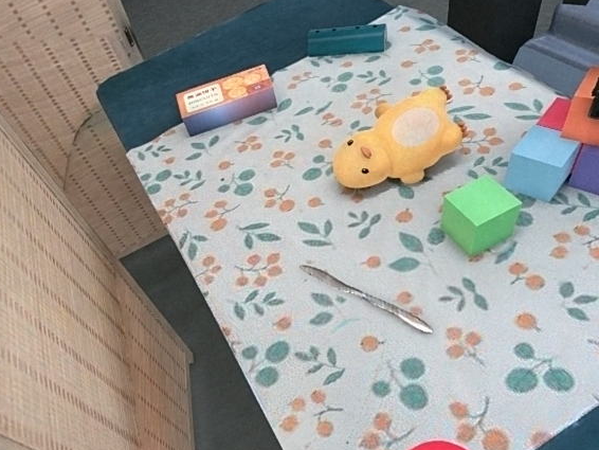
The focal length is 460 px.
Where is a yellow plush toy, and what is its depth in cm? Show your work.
Pixel: (395, 151)
Edge pixels: (349, 187), (452, 96)
Size in pixels = sqrt((452 - 349)^2 + (187 - 96)^2) = 137 px
True size ≈ 21.3 cm
Depth = focal length * true size / size in pixels = 460 * 21.3 / 137 = 71.5 cm
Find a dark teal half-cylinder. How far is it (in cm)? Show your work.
Pixel: (358, 43)
Edge pixels: (306, 44), (387, 37)
Size in pixels = sqrt((387 - 306)^2 + (44 - 37)^2) = 81 px
True size ≈ 17.5 cm
Depth = focal length * true size / size in pixels = 460 * 17.5 / 81 = 99.4 cm
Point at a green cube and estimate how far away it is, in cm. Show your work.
Pixel: (480, 211)
Edge pixels: (465, 184), (495, 244)
Size in pixels = sqrt((495 - 465)^2 + (244 - 184)^2) = 67 px
True size ≈ 9.7 cm
Depth = focal length * true size / size in pixels = 460 * 9.7 / 67 = 66.6 cm
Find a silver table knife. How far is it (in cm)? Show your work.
Pixel: (406, 316)
Edge pixels: (301, 264), (432, 330)
Size in pixels = sqrt((432 - 301)^2 + (330 - 264)^2) = 147 px
True size ≈ 22.1 cm
Depth = focal length * true size / size in pixels = 460 * 22.1 / 147 = 69.2 cm
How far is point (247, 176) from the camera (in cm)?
89.2
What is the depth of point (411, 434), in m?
0.559
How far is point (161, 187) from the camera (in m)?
0.932
